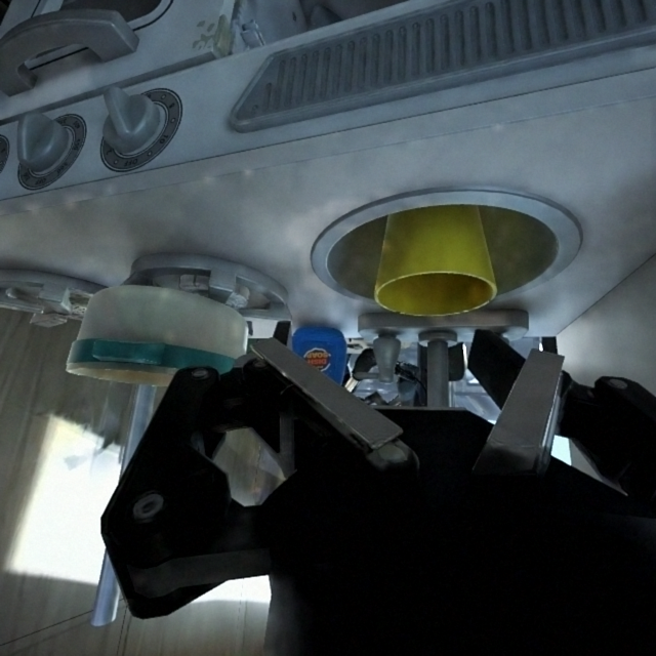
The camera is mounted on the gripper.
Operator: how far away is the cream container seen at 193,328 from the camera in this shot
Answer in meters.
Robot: 0.228
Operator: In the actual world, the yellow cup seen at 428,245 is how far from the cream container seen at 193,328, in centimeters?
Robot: 16.0
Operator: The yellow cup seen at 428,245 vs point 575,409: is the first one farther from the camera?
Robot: Yes
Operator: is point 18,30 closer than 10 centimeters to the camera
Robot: No
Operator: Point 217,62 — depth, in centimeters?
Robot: 19.3
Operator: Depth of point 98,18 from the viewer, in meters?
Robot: 0.205
